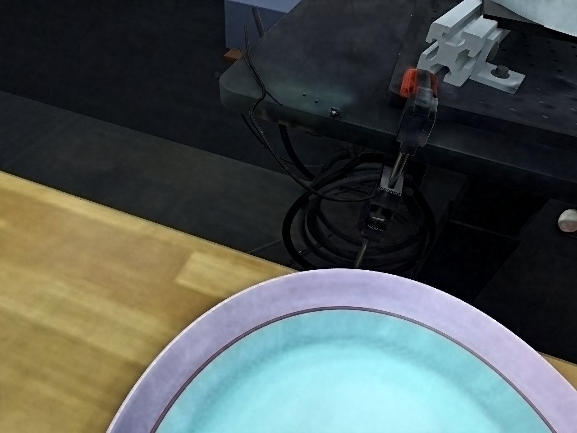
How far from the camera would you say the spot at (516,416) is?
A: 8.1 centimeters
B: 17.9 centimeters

B

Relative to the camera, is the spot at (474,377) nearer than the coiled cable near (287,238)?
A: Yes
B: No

A

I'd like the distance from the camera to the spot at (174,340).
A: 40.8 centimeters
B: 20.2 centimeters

B

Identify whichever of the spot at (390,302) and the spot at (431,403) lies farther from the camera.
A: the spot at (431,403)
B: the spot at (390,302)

B

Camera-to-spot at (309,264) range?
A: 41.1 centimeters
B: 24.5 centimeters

A

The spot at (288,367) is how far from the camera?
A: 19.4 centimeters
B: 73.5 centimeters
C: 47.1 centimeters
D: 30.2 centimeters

A

